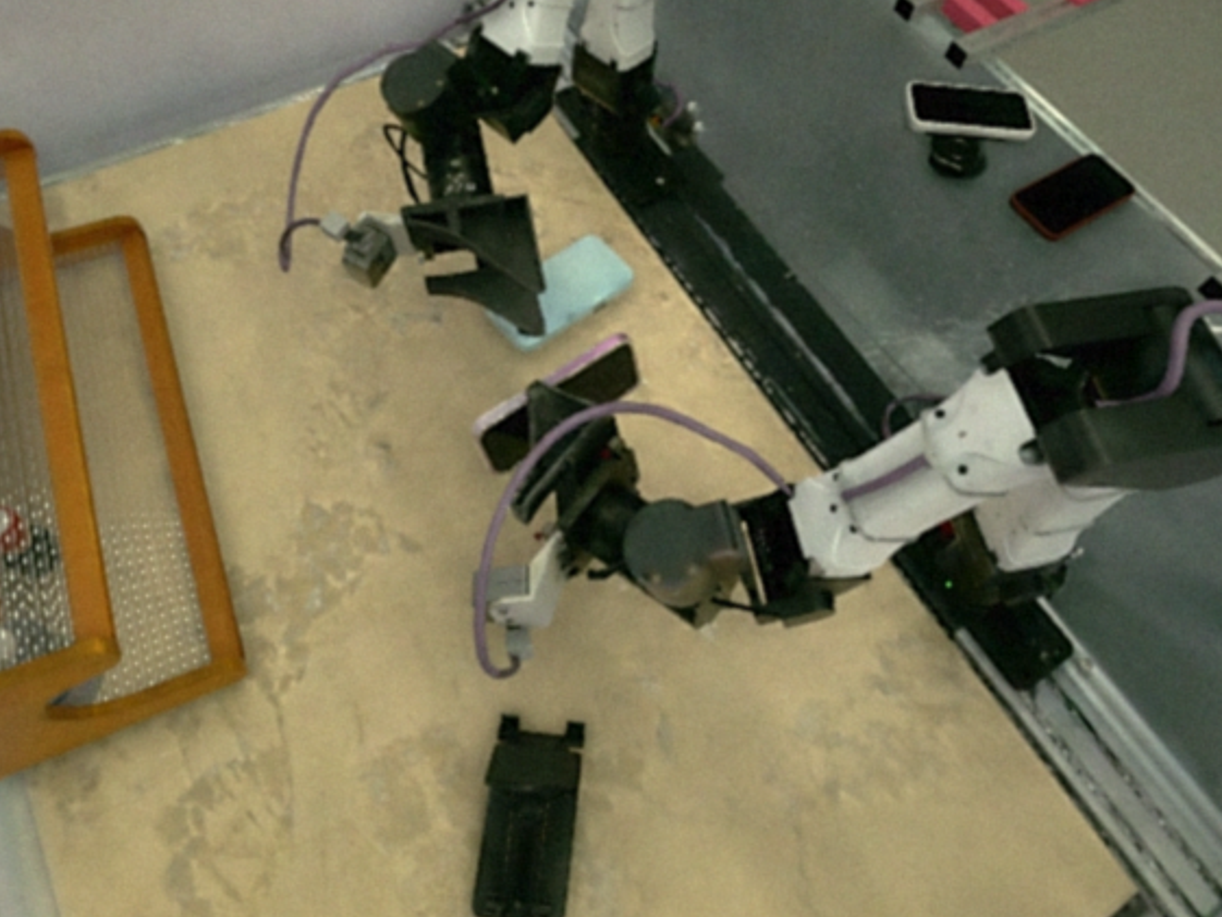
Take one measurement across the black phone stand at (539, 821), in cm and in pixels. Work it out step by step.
True span ≈ 7.0 cm
Opposite edges: (483, 815), (574, 825)
Apparent span = sqrt((574 - 483)^2 + (825 - 815)^2) = 92 px
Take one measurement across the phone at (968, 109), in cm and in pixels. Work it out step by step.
True span ≈ 15.5 cm
Opposite edges: (906, 104), (1032, 116)
Apparent span = sqrt((1032 - 906)^2 + (116 - 104)^2) = 127 px
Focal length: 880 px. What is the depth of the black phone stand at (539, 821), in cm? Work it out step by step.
Depth = focal length * true span / apparent span = 880 * 7.0 / 92 = 67.0 cm
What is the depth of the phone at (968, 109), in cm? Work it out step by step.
Depth = focal length * true span / apparent span = 880 * 15.5 / 127 = 107.4 cm
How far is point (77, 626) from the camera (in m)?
0.577
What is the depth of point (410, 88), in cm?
69.9
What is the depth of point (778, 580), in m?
0.579
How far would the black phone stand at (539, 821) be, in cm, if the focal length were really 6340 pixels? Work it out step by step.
Depth = focal length * true span / apparent span = 6340 * 7.0 / 92 = 482.4 cm
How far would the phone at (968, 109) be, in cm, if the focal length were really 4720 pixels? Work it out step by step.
Depth = focal length * true span / apparent span = 4720 * 15.5 / 127 = 576.1 cm
